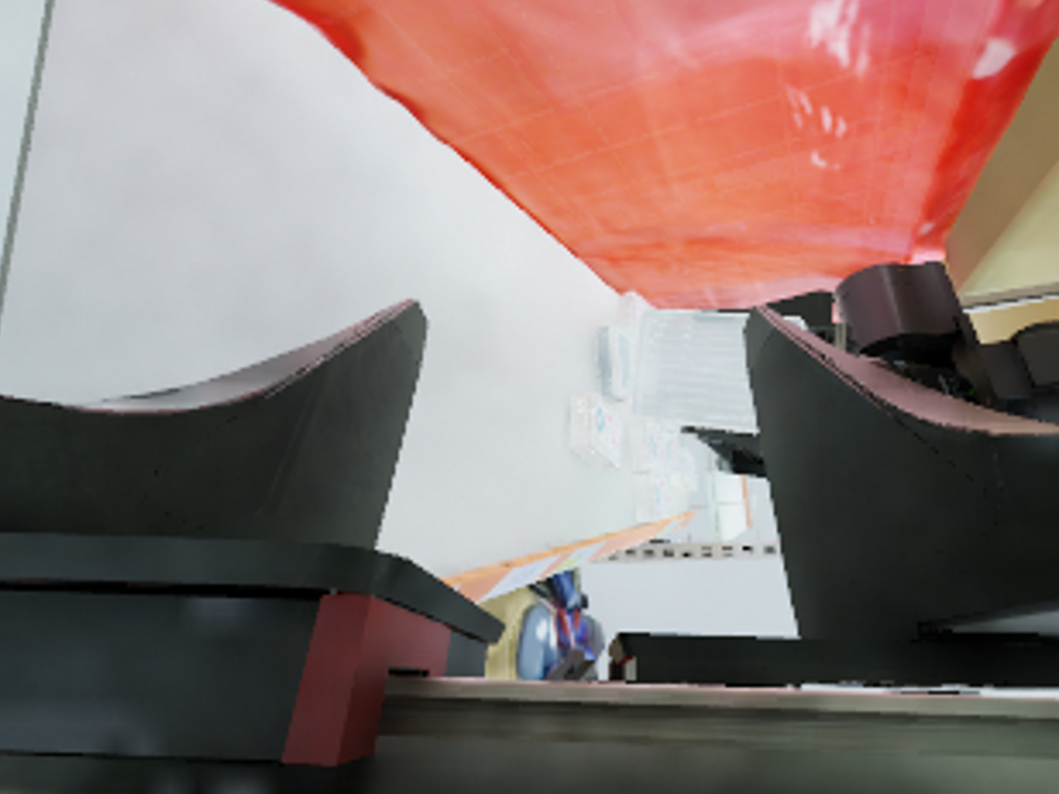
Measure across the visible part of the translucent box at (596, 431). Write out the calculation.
Physical size ≈ 7.5 cm
Opposite edges: (596, 392), (596, 467)
Size in the image = 467 - 392 = 75 px
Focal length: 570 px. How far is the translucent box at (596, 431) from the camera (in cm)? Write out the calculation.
Distance from the camera = focal length × physical size / size in the image = 570 × 7.5 / 75 = 57.0 cm
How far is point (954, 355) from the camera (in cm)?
39.1
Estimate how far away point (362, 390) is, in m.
0.117
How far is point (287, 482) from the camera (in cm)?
9.2
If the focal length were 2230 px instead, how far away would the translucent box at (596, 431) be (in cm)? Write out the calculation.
Distance from the camera = focal length × physical size / size in the image = 2230 × 7.5 / 75 = 223.0 cm
